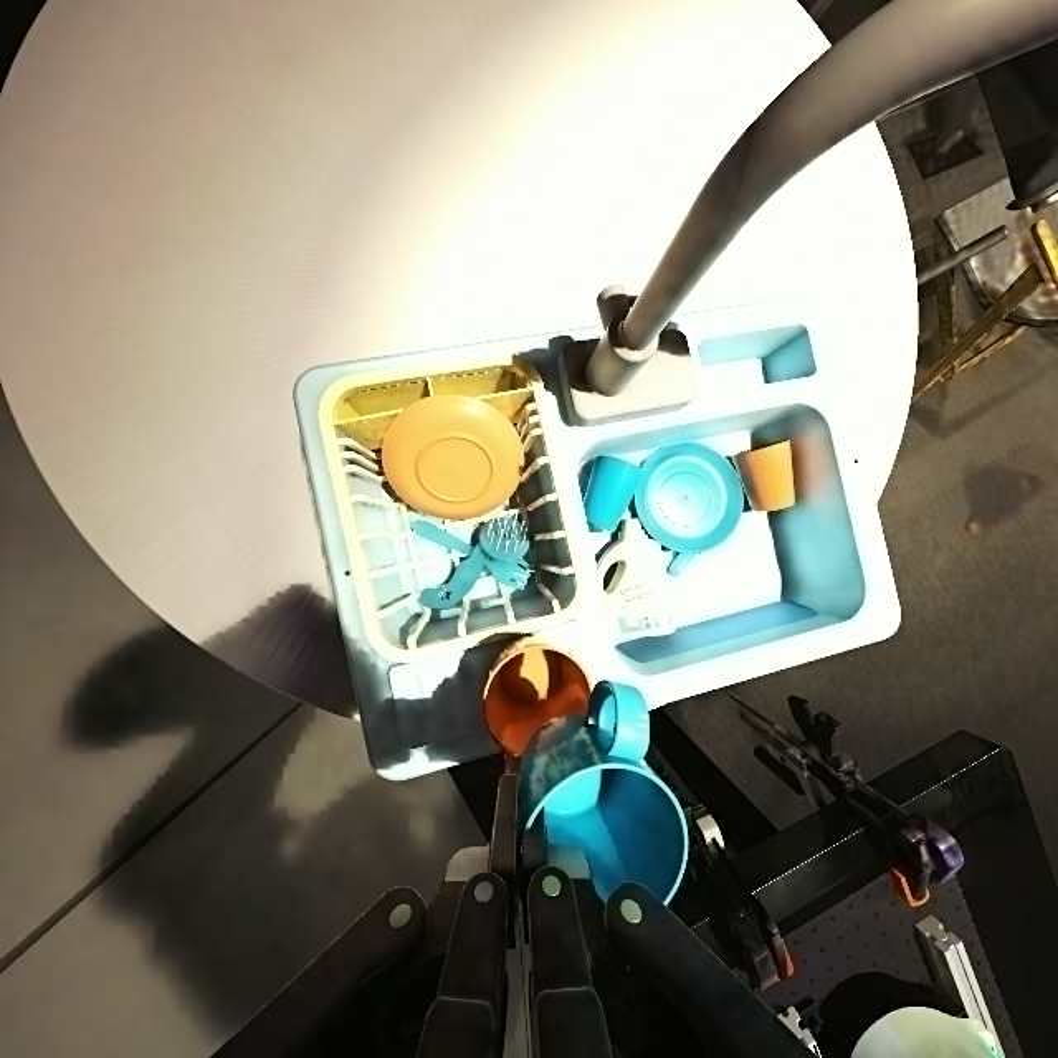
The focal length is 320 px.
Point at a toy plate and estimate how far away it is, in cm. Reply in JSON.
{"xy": [467, 475], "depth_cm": 22.8}
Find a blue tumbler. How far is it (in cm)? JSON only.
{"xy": [600, 508], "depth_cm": 24.8}
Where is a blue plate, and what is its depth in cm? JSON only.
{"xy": [696, 480], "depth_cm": 28.7}
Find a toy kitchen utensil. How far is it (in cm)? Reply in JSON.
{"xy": [503, 548], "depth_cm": 24.7}
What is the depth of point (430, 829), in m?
1.015
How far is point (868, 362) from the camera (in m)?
0.360
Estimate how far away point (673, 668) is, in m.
0.223
